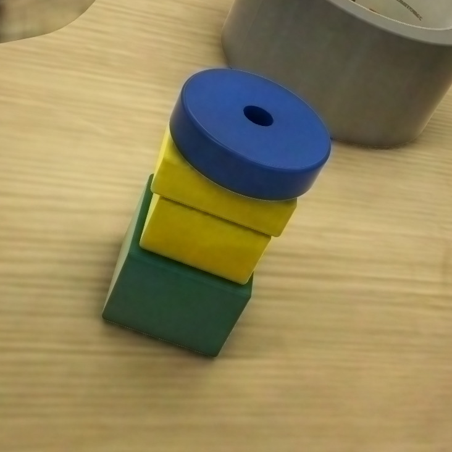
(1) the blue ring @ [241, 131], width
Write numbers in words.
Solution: thirty-six millimetres
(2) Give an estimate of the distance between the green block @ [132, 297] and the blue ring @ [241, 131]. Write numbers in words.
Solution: fifty-three millimetres
